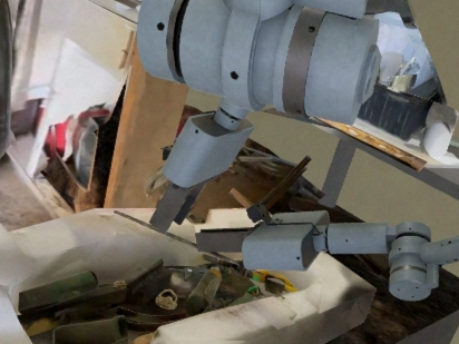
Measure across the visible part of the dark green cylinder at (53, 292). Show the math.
Physical size ~ 12.6 cm
Edge pixels: (17, 305), (96, 278)
Size in pixels = sqrt((96 - 17)**2 + (305 - 278)**2) = 83 px
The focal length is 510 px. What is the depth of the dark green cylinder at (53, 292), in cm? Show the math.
Depth = focal length * physical size / size in pixels = 510 * 12.6 / 83 = 77.4 cm
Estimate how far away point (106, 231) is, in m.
0.950
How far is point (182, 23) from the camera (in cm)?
30.6
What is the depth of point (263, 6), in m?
0.286
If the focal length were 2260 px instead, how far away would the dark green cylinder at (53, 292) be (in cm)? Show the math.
Depth = focal length * physical size / size in pixels = 2260 * 12.6 / 83 = 343.1 cm
